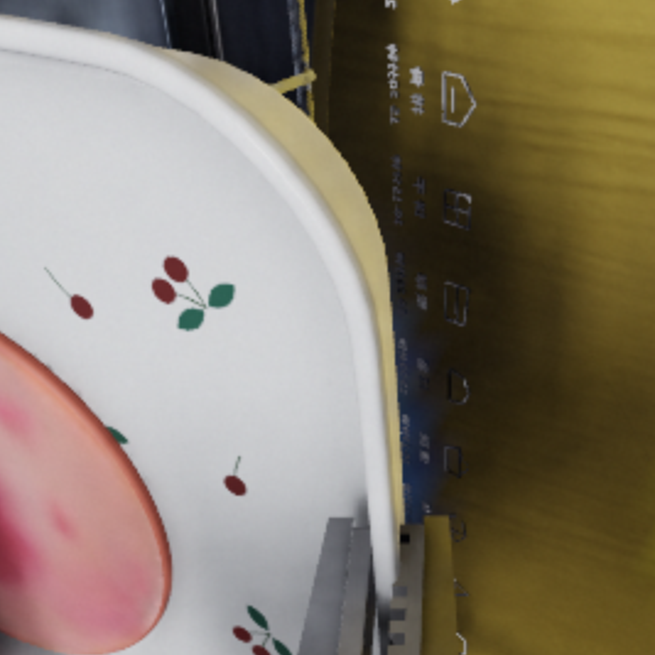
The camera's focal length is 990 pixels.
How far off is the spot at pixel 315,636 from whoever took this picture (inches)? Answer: About 4.7in.
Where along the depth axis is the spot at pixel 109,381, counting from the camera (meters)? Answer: About 0.161m.
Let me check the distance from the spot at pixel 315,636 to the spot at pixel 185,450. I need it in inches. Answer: About 2.0in.
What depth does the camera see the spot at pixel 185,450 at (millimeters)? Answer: About 161mm.
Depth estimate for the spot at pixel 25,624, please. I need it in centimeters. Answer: About 21.0cm.
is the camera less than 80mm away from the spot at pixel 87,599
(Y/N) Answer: N.
